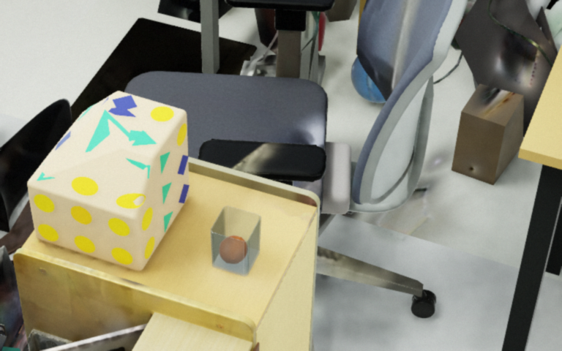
Along the optical axis, the spot at <459, 303> is offset behind the large patterned block at <127, 138> by 4 ft.
Taking the clear plastic cup at <228, 261> as the reference, the brown carton at <499, 110> is farther away by 5 ft.
Judging by eye, the spot at <421, 80> is 8 ft from the camera.
Checking the spot at <147, 285> against the spot at <321, 254>, the one with less depth is the spot at <147, 285>.
Seen from the camera, the spot at <296, 346> lies at a depth of 7 ft.
The real-world distance between the clear plastic cup at <228, 261> and the brown carton at <499, 110> is approximately 5 ft.
The distance from the camera to the spot at <194, 195> is 7 ft.
The real-world distance between the spot at <194, 195> and the spot at <459, 303> is approximately 4 ft.
